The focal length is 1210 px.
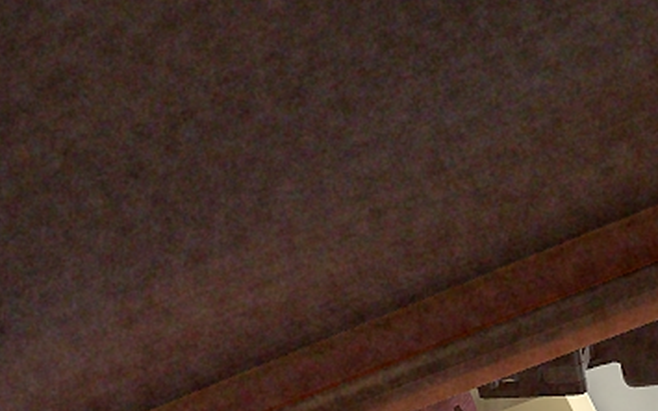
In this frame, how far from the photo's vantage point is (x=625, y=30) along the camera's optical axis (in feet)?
1.384

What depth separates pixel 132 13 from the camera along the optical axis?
0.451 m

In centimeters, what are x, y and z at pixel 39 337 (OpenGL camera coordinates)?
(-11.9, -5.5, -49.6)

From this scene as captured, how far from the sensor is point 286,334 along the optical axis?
47.6cm

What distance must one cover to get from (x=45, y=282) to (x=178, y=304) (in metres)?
0.057

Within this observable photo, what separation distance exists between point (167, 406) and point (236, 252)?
0.076 m

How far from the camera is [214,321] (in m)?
0.480

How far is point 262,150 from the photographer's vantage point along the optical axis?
45.7 centimetres

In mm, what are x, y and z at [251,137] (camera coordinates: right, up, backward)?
(-29, 26, -456)

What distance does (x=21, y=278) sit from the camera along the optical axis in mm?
490

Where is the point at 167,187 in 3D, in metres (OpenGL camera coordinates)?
(-0.063, 0.007, -0.468)

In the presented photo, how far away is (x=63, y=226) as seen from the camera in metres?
0.480

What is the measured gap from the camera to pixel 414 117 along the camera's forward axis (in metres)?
0.443

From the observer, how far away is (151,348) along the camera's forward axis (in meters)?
0.489
